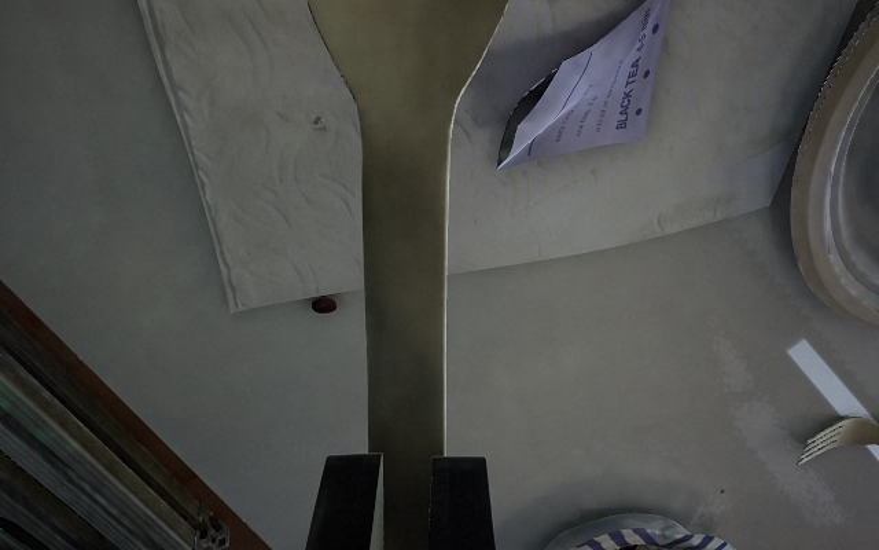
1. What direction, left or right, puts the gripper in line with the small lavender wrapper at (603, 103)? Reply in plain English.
The side of the gripper that the small lavender wrapper at (603, 103) is on is the right.
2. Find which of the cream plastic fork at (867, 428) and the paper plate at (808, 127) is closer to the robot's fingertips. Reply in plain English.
Comparing distances from the fingertips to the cream plastic fork at (867, 428) and to the paper plate at (808, 127), the shorter one belongs to the paper plate.
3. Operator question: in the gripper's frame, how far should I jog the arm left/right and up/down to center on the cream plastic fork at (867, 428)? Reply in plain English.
To line the gripper up with the cream plastic fork at (867, 428) in its own frame, it should move 25.8 cm to the right and 19.2 cm down.
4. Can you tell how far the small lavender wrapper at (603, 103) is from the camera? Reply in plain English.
From the look of it, the small lavender wrapper at (603, 103) is 29.0 cm from the camera.
